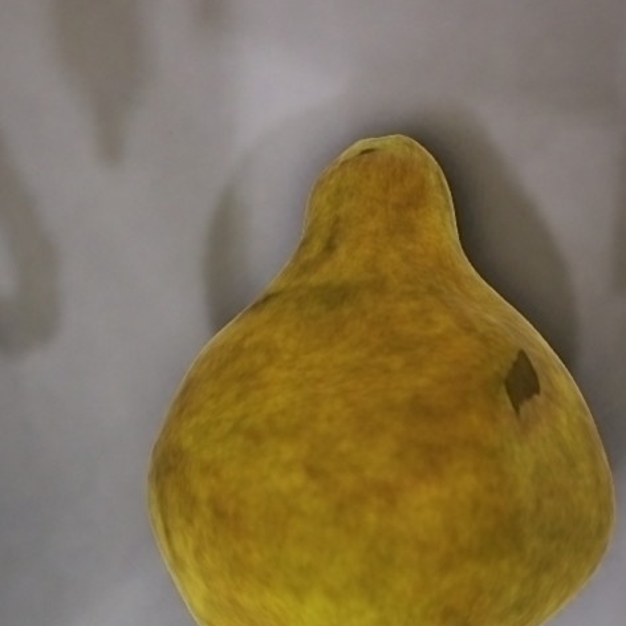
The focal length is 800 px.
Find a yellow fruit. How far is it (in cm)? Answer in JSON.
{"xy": [405, 419], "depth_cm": 10.6}
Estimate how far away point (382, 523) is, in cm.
10.4
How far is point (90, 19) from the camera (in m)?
0.187
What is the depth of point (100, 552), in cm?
19.4
